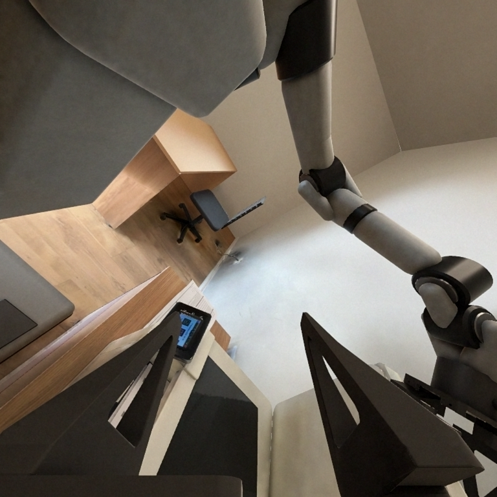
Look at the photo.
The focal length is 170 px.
Question: Distance from the jaw tips to pixel (192, 24) along the approach axis?
Options: 2.3 inches | 3.8 inches
Answer: 3.8 inches

Question: how far r the fingers from pixel (283, 85)
Options: 14.3 inches | 9.1 inches | 22.4 inches
Answer: 14.3 inches

Question: Say whether the arm needs to shift left or right to align with pixel (192, 24).
Options: left | right
Answer: left

Question: Give the distance from the end effector fingertips to pixel (54, 59).
Options: 6.3 inches | 4.3 inches | 9.0 inches | 13.0 inches
Answer: 9.0 inches

Question: Pixel (192, 24): how far above or below the gripper axis, as the wrist camera sees it?
Options: 7.5 inches up | 7.5 inches down
Answer: 7.5 inches up

